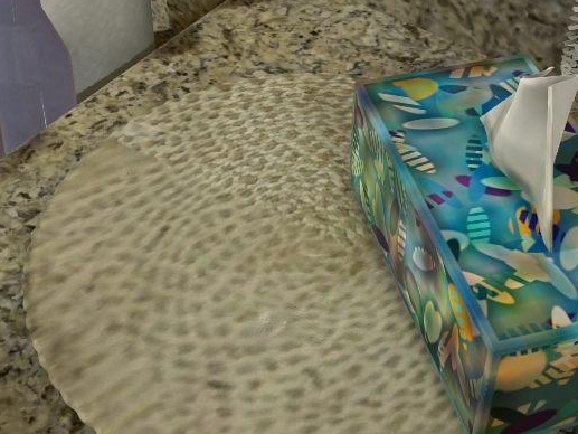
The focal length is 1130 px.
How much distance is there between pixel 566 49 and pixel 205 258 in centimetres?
31.0

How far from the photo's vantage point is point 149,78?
2.835 ft

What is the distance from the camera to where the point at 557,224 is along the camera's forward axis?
62.0 centimetres

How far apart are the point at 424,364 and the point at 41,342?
0.740ft

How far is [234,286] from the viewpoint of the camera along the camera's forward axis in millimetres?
703

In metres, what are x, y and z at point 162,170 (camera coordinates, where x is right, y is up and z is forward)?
(-0.087, 0.032, 0.781)

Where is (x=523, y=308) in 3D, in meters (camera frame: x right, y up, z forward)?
(0.120, -0.047, 0.576)

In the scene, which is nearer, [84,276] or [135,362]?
[135,362]

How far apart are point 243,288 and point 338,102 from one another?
0.643ft

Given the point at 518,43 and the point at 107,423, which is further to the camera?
the point at 518,43

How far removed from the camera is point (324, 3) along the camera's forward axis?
938 mm

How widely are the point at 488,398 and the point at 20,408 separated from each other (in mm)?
262

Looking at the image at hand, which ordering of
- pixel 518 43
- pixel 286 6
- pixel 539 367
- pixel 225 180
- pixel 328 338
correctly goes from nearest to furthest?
1. pixel 539 367
2. pixel 328 338
3. pixel 225 180
4. pixel 518 43
5. pixel 286 6

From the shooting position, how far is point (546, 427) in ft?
2.04

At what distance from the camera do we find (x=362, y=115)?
706mm

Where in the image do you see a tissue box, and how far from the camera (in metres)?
(562, 327), 0.567 metres

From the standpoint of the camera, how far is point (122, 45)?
3.084ft

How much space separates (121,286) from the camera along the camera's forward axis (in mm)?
703
